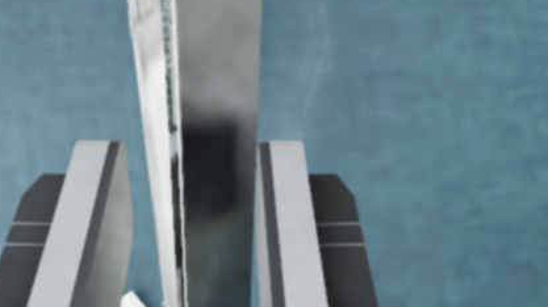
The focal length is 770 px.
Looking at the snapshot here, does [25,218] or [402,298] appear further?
[402,298]

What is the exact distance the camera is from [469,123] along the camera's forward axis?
16.26 inches

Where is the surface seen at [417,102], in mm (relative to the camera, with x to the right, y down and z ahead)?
(76, -27, 410)

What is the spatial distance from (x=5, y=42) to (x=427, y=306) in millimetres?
255

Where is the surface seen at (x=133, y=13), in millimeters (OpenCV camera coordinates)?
(-62, -62, 336)

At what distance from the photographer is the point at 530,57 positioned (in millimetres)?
422

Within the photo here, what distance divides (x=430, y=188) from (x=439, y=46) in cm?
7.6

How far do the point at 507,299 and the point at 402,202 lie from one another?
7.4 centimetres

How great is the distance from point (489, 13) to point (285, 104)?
0.404 feet

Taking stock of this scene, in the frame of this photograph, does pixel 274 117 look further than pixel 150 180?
Yes

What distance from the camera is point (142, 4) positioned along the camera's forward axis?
13.21 inches

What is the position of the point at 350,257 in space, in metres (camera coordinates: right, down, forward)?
(0.010, 0.014, 0.103)

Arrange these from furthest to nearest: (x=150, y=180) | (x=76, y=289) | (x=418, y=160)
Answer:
(x=418, y=160)
(x=150, y=180)
(x=76, y=289)

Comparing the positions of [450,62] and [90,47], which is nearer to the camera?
[90,47]

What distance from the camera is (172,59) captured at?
88 mm

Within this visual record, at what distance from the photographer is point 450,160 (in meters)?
0.409

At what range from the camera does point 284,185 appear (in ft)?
0.354

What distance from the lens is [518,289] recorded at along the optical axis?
40.7 centimetres

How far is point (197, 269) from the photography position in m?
0.129

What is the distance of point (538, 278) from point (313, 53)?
167mm

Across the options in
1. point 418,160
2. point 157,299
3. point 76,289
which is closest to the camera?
point 76,289

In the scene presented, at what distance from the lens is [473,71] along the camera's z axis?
416 mm
